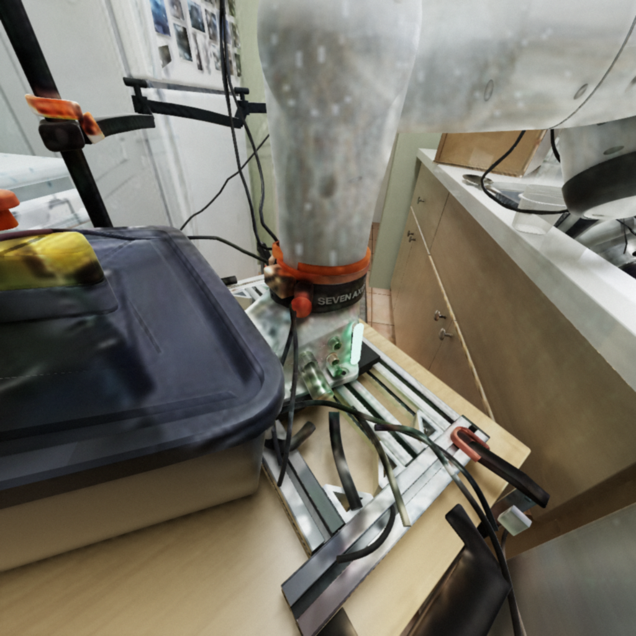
Query: the camera and the surface at [354, 438] more than 6 in apart?
Result: Yes.
Query: the camera and the surface at [541, 472] more than 11 in apart?
Result: Yes.
Query: the camera and the surface at [228, 563] more than 4.9 in apart?
Result: Yes.
